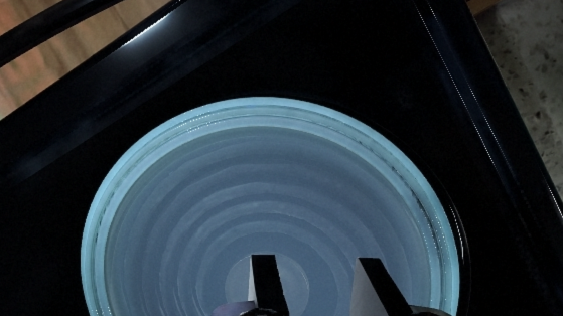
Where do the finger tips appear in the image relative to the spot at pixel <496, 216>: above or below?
below
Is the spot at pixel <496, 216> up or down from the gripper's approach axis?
down
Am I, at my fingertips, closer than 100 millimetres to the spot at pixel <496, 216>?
nope
